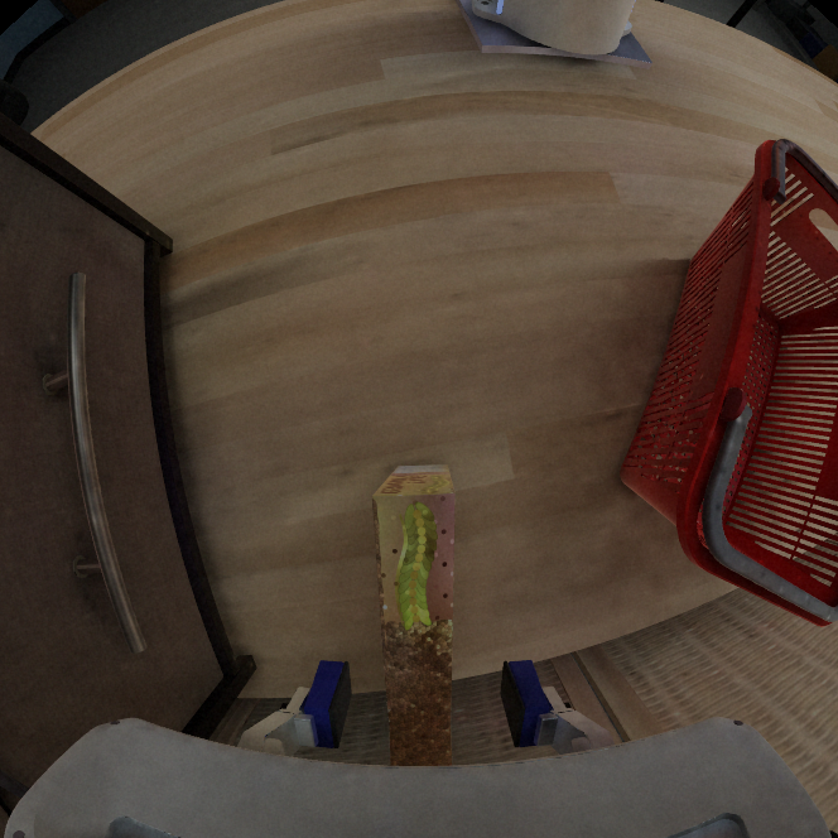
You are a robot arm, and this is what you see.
To touch the red shopping basket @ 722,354, the robot must shift its gripper 16 centimetres right, 15 centimetres up and 3 centimetres forward.
In the end effector frame, the vertical misalignment between the approach axis and pixel 169,241 is 27 centimetres up.
Distance from the claw tips to pixel 112,482 is estimated at 20 centimetres.
The axial distance from the jaws to pixel 169,241 is 14 centimetres.
